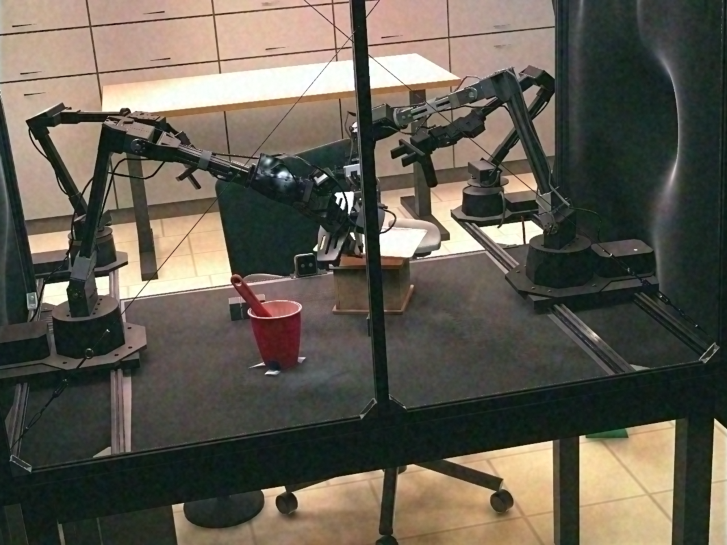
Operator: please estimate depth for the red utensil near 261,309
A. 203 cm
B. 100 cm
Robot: A.
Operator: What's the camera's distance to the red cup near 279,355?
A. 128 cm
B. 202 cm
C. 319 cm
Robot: B.
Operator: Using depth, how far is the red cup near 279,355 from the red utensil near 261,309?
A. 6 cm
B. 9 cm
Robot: B.
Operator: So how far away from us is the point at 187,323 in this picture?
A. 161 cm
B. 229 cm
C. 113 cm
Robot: B.
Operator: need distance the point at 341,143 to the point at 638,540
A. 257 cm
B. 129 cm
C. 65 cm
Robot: B.
